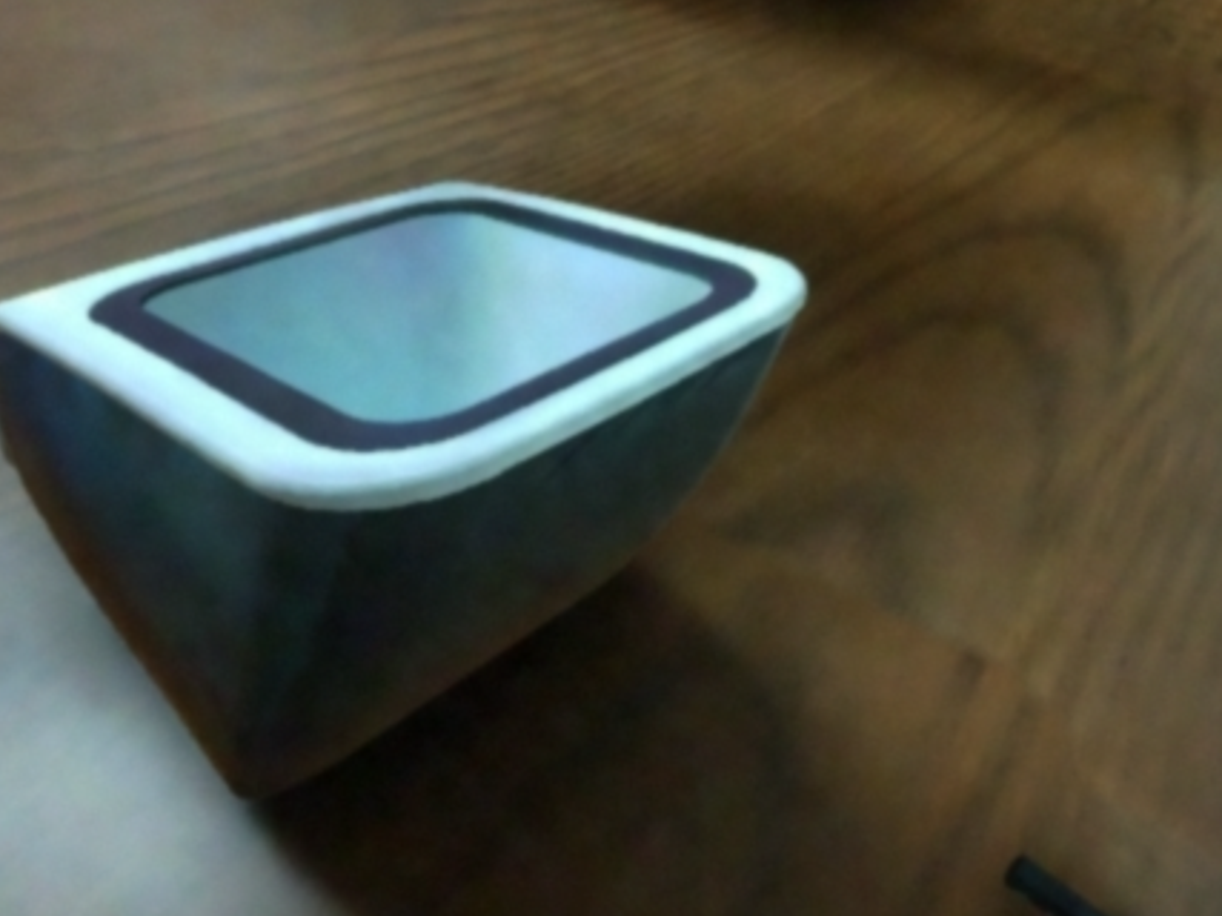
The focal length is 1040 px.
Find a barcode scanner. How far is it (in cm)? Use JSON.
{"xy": [258, 565], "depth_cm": 11.8}
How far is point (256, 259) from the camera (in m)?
0.173
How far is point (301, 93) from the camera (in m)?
0.345
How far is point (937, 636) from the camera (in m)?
0.230
